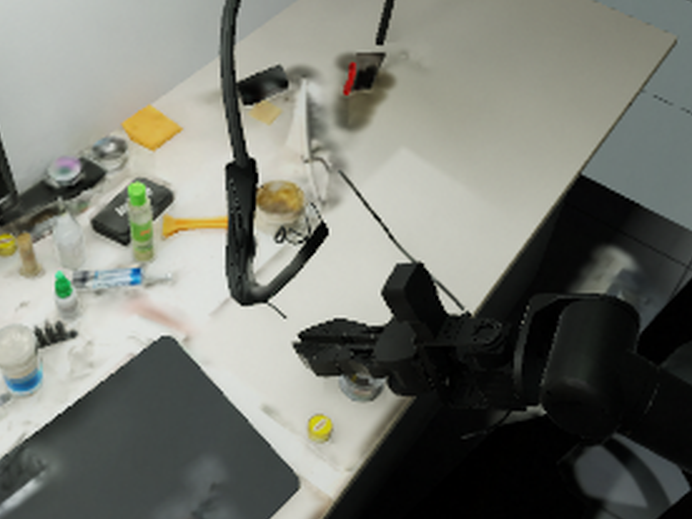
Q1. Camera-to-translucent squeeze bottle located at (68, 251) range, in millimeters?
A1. 1145

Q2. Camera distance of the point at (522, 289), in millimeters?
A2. 2165

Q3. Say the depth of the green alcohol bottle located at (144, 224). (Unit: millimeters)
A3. 1140

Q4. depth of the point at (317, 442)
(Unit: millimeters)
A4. 1048

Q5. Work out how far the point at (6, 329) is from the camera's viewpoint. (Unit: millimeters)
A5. 1021

